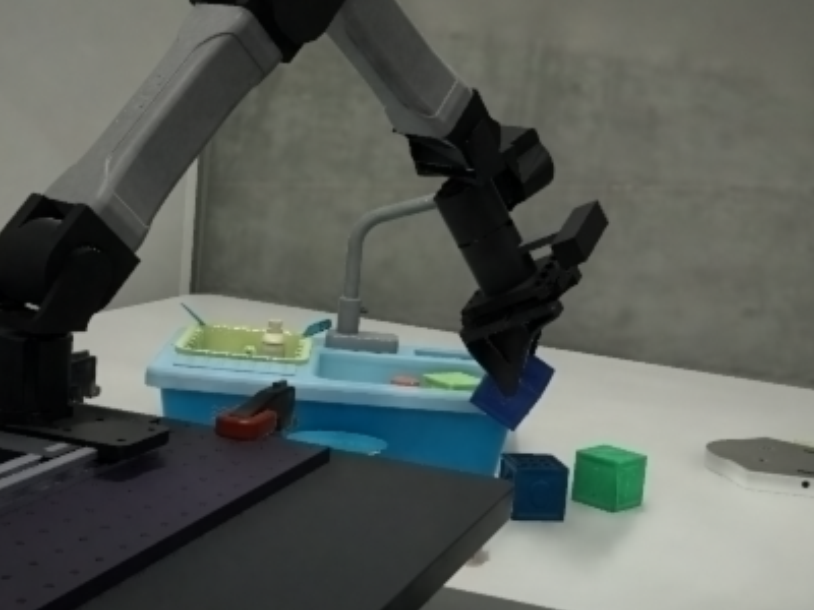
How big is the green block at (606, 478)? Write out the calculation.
Physical size ≈ 7.4 cm
Opposite edges: (574, 474), (644, 483)
Size in pixels = √((644 − 574)² + (483 − 474)²) = 71 px
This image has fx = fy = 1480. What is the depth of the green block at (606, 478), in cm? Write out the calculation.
Distance from the camera = focal length × physical size / size in pixels = 1480 × 7.4 / 71 = 154.3 cm
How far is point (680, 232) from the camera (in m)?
2.36
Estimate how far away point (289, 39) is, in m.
1.10
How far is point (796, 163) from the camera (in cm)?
230.0
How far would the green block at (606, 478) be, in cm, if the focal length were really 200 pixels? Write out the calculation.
Distance from the camera = focal length × physical size / size in pixels = 200 × 7.4 / 71 = 20.8 cm
